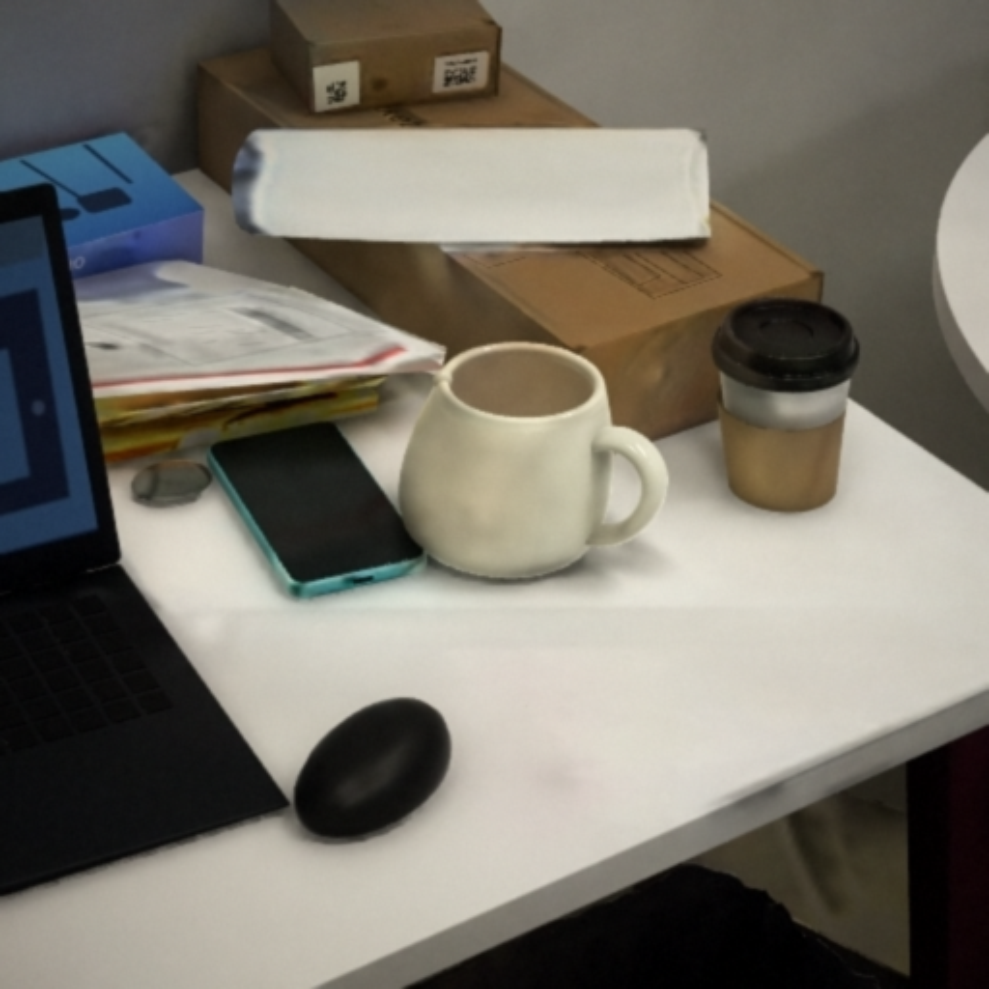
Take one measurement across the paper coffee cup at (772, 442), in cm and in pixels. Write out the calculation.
Physical size ~ 6.8 cm
Edges: (722, 439), (842, 447)
Apparent size = sqrt((842 - 722)**2 + (447 - 439)**2) = 120 px
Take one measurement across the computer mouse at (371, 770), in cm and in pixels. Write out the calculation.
Physical size ~ 5.9 cm
Edges: (340, 723), (403, 818)
Apparent size = sqrt((403 - 340)**2 + (818 - 723)**2) = 114 px
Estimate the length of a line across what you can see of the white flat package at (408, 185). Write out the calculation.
Physical size ~ 29.7 cm
Edges: (231, 185), (708, 185)
Apparent size = 708 - 231 = 477 px
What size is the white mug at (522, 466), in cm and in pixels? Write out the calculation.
Physical size ~ 13.0 cm
Edges: (475, 347), (563, 566)
Apparent size = sqrt((563 - 475)**2 + (566 - 347)**2) = 236 px
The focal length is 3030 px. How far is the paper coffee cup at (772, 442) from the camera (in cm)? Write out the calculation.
Depth = focal length * physical size / apparent size = 3030 * 6.8 / 120 = 171.7 cm
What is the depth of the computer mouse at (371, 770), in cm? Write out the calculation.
Depth = focal length * physical size / apparent size = 3030 * 5.9 / 114 = 156.8 cm
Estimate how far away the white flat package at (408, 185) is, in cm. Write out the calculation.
Depth = focal length * physical size / apparent size = 3030 * 29.7 / 477 = 188.7 cm
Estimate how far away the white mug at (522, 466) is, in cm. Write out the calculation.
Depth = focal length * physical size / apparent size = 3030 * 13.0 / 236 = 166.9 cm
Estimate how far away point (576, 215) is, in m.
1.830
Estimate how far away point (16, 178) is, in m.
1.947
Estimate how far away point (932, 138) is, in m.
2.557
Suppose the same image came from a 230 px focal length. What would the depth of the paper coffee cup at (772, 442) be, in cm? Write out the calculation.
Depth = focal length * physical size / apparent size = 230 * 6.8 / 120 = 13.0 cm
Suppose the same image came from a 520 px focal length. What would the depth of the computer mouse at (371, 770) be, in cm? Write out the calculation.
Depth = focal length * physical size / apparent size = 520 * 5.9 / 114 = 26.9 cm
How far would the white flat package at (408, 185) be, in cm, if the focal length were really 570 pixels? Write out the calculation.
Depth = focal length * physical size / apparent size = 570 * 29.7 / 477 = 35.5 cm
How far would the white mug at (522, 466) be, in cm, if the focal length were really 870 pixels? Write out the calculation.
Depth = focal length * physical size / apparent size = 870 * 13.0 / 236 = 47.9 cm
